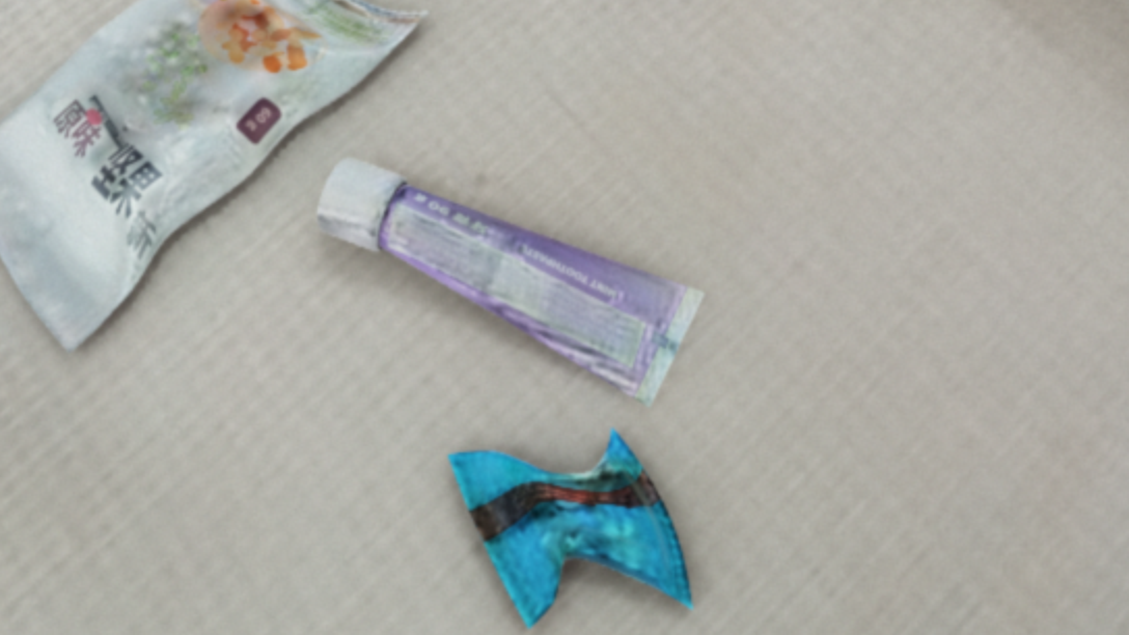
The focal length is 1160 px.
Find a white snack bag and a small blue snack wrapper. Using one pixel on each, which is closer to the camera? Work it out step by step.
White snack bag: at (231, 92), depth: about 51.9 cm
Small blue snack wrapper: at (526, 526), depth: about 43.8 cm
Compare the depths: 43.8 < 51.9
Answer: small blue snack wrapper
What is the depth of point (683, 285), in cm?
49.1
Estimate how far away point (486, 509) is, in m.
0.45
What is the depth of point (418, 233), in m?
0.48
